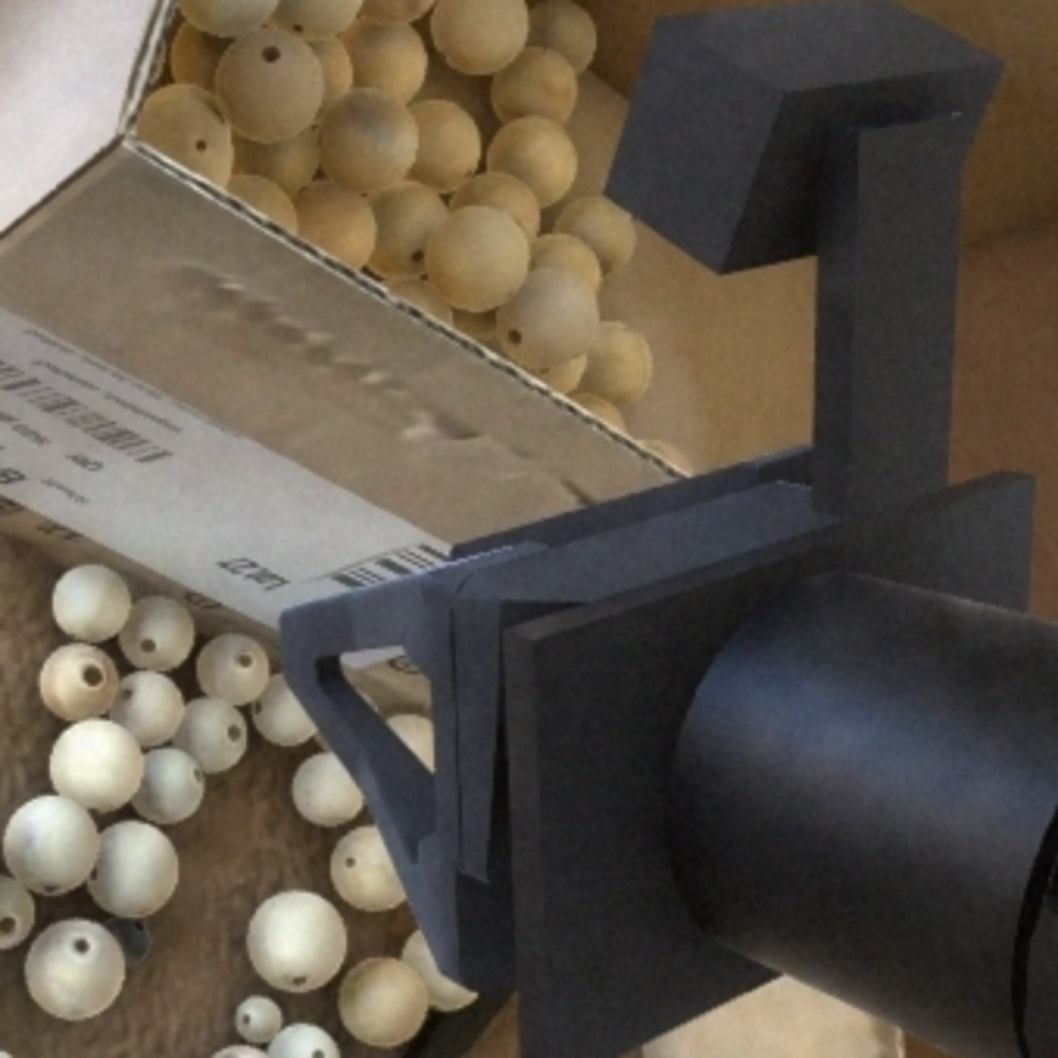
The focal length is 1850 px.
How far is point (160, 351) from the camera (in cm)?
37.8
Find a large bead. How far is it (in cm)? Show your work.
Location: (376, 984)
Endpoints: (337, 1001), (426, 1001)
Apparent size = 426 - 337 = 89 px
Physical size ≈ 2.4 cm
Distance = focal length × physical size / apparent size = 1850 × 2.4 / 89 = 49.9 cm
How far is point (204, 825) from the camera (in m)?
0.504
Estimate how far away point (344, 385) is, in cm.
37.6
